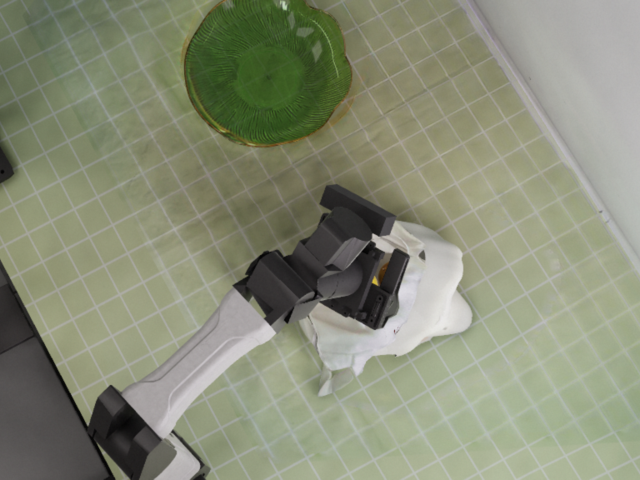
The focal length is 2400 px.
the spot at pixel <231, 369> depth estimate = 3.23 metres
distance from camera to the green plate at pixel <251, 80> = 3.34 metres
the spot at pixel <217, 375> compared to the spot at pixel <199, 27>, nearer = the spot at pixel <217, 375>
